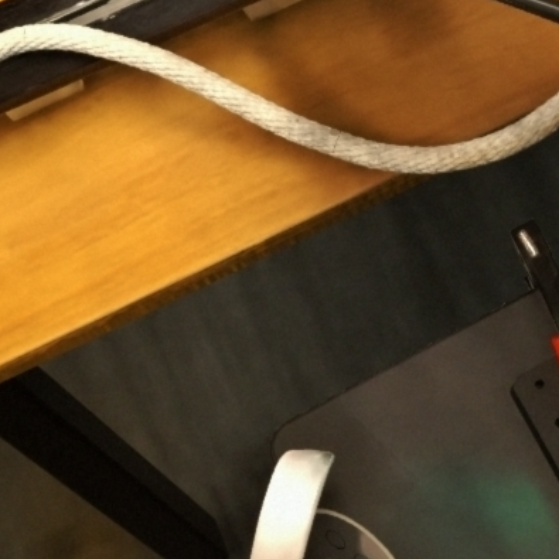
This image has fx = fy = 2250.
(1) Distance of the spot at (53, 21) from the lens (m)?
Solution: The spot at (53, 21) sits about 1.39 metres away.
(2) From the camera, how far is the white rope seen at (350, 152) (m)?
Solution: Looks like 1.35 metres.
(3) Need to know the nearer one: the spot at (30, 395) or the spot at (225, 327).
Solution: The spot at (30, 395) is nearer the lens.
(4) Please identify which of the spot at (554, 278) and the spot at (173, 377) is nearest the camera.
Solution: The spot at (554, 278) is closer.
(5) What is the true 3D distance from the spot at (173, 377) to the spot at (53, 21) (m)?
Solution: Estimated: 0.80 metres.
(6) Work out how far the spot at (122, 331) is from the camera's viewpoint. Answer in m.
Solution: I'd say 2.17 metres.
